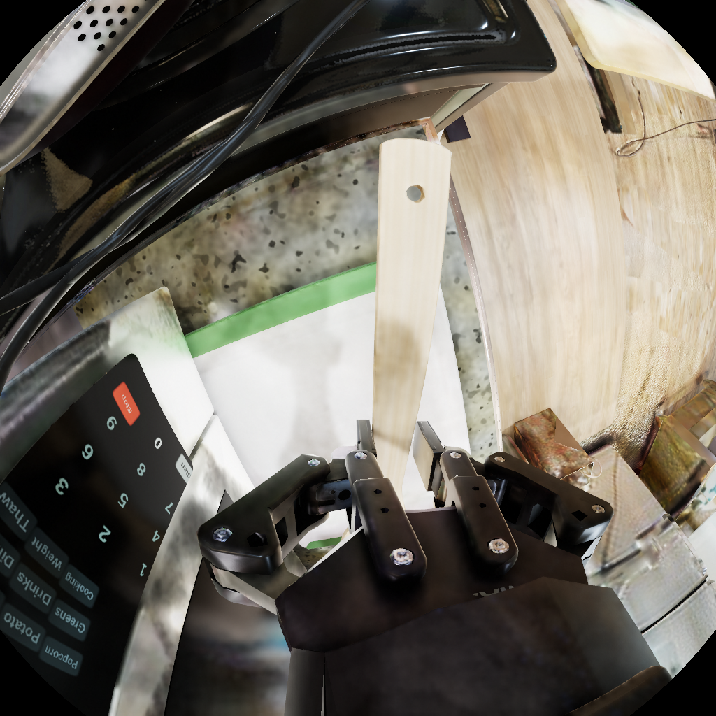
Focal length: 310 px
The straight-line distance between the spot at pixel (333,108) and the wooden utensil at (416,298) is 3.8 inches.
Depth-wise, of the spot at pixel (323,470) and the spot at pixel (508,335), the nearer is the spot at pixel (323,470).
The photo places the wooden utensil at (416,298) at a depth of 4.8 inches.
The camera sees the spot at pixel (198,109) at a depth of 3.8 inches.
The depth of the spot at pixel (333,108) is 4.3 inches.
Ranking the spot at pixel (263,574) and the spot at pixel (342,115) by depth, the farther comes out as the spot at pixel (342,115).
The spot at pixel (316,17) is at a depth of 3.1 inches.
